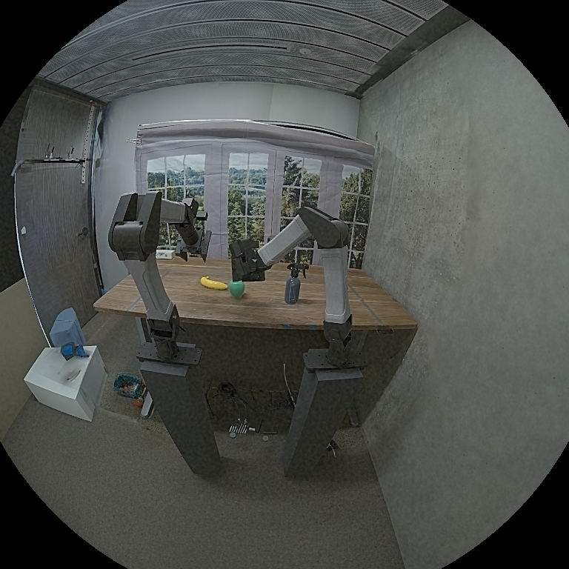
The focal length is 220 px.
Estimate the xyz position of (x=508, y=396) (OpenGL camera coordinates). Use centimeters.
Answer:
(67.4, -33.5, -36.6)

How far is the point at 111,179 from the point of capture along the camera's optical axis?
1651 mm

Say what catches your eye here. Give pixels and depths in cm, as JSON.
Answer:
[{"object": "teal basket", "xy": [127, 392], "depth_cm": 118.9}, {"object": "spray bottle", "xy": [291, 287], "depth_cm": 92.1}, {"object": "white box", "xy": [65, 379], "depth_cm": 87.5}]

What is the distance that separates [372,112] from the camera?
134.4 cm

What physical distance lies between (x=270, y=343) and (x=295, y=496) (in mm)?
1389

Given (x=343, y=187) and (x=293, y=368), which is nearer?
(x=343, y=187)

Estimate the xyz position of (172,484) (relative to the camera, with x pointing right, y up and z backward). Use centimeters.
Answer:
(-59.2, -106.0, -74.3)

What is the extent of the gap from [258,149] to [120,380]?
1901 mm

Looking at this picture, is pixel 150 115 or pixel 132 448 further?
pixel 150 115

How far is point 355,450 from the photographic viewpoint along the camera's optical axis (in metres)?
1.083

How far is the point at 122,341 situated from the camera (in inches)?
66.92

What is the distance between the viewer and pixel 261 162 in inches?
48.11

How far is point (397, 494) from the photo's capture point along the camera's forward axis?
0.669 meters

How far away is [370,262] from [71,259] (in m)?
2.729

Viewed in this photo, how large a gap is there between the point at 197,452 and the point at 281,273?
3.391 feet

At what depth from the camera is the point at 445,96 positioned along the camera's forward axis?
582 mm

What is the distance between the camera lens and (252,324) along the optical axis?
0.807m

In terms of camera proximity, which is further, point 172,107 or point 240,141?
point 172,107
